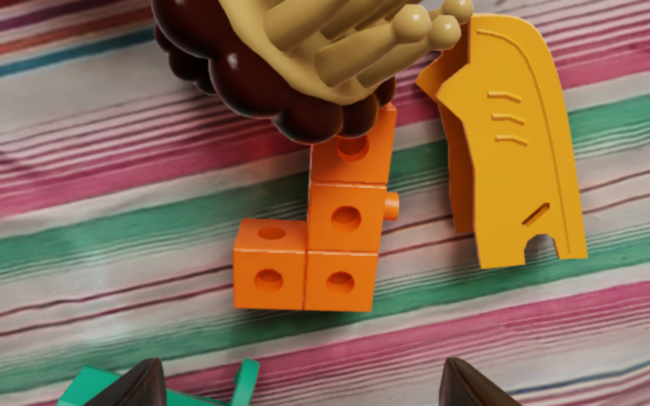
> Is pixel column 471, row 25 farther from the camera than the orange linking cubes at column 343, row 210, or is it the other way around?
the orange linking cubes at column 343, row 210
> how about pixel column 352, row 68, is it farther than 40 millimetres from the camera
yes
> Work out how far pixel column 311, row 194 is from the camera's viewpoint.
115 millimetres
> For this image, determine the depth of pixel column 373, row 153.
112 millimetres
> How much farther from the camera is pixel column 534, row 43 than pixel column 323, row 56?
23 millimetres
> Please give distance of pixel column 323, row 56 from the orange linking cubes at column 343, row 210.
55 millimetres
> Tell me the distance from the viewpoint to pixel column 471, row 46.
99 millimetres
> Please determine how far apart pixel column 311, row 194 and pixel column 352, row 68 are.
47 millimetres
